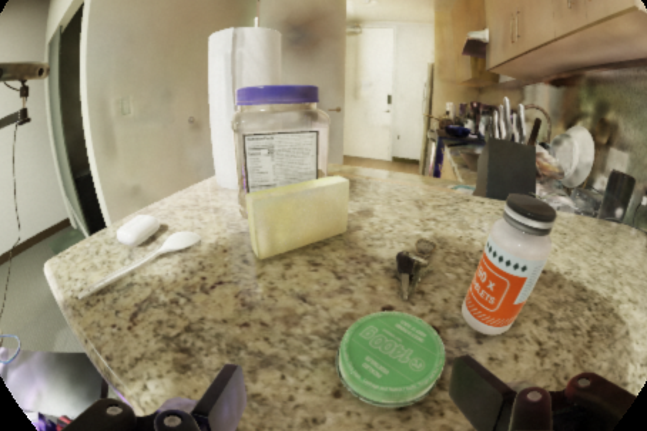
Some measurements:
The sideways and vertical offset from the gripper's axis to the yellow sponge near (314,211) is 2.2 centimeters left and 8.7 centimeters up.
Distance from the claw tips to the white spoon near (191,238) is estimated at 24.4 centimeters.
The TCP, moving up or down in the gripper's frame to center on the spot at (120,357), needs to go 3.8 centimeters down.
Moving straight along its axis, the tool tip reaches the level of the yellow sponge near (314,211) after 16.8 centimeters.
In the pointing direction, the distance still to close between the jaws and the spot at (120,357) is 3.0 centimeters.
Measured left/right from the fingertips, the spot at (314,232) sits 2.3 centimeters left.
